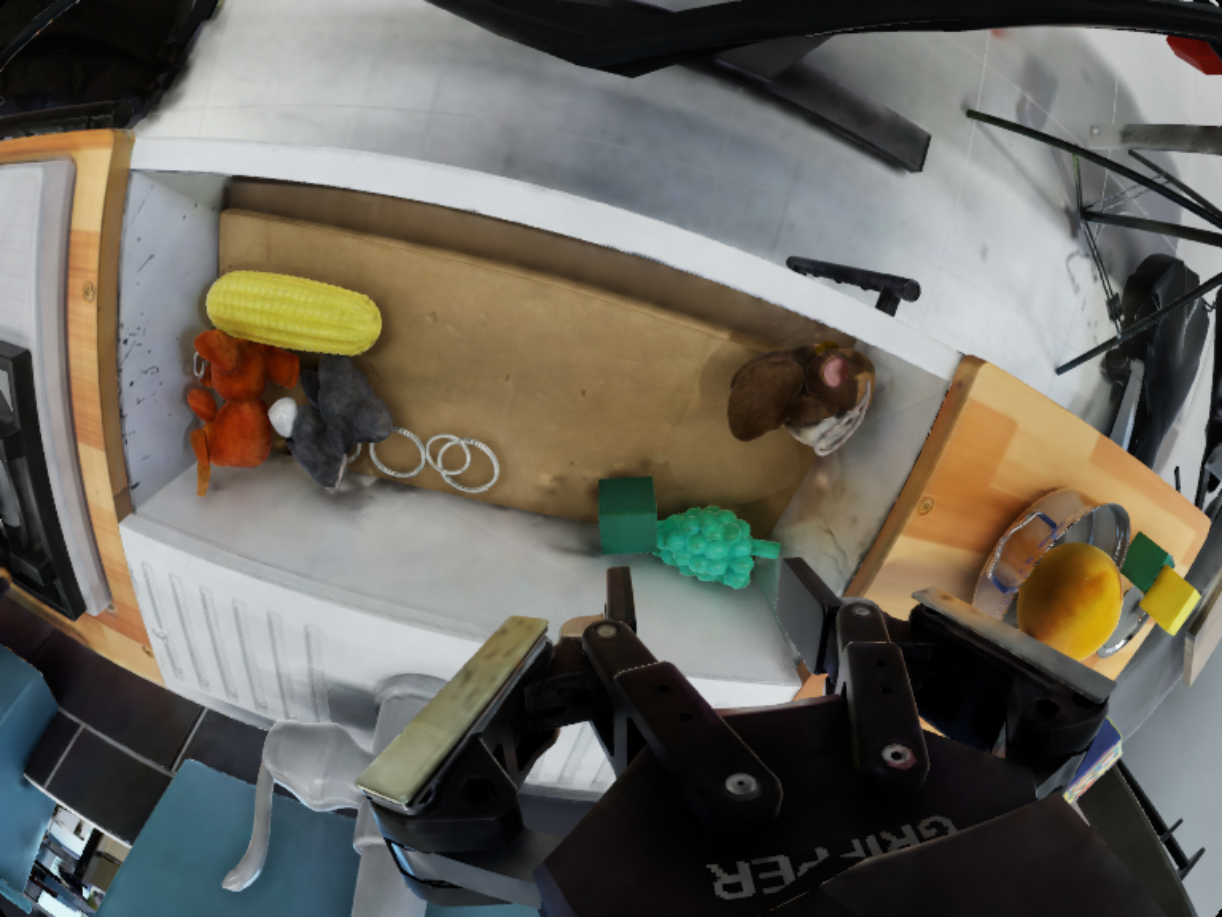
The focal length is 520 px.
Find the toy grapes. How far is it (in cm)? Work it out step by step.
Position in the image: (715, 550)
Endpoints: (705, 581), (726, 509)
Span in the image = sqrt((726 - 705)^2 + (581 - 509)^2) = 75 px
Actual span: about 4.0 cm
Depth = focal length * actual span / span in the image = 520 * 4.0 / 75 = 27.7 cm
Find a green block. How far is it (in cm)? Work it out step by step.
Position in the image: (630, 505)
Endpoints: (625, 477), (629, 553)
Span in the image = sqrt((629 - 625)^2 + (553 - 477)^2) = 76 px
Actual span: about 4.0 cm
Depth = focal length * actual span / span in the image = 520 * 4.0 / 76 = 27.4 cm
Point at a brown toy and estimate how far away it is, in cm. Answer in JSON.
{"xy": [790, 389], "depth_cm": 20.6}
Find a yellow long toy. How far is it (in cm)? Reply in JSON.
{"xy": [291, 325], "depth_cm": 18.8}
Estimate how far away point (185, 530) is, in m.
0.178
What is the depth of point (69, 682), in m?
0.164
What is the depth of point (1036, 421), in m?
0.169
